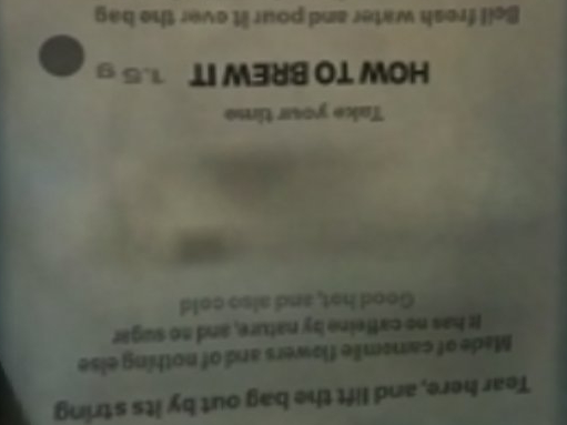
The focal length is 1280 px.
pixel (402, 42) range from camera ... 0.113 m.
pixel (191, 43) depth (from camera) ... 0.113 m.
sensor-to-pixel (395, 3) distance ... 0.112 m.
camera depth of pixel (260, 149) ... 0.115 m.
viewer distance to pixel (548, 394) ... 0.120 m.
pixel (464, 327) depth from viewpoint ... 0.117 m.
